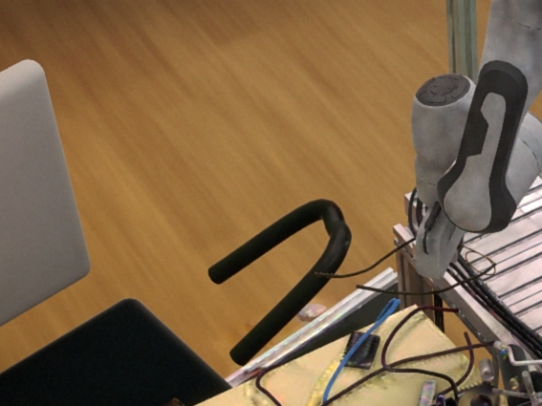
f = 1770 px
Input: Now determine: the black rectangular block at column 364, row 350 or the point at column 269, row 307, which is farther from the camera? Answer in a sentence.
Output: My answer is the point at column 269, row 307.
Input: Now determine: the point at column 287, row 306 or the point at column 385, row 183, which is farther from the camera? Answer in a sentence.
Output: My answer is the point at column 385, row 183.
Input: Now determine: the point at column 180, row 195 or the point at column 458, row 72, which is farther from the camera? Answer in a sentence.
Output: My answer is the point at column 180, row 195.
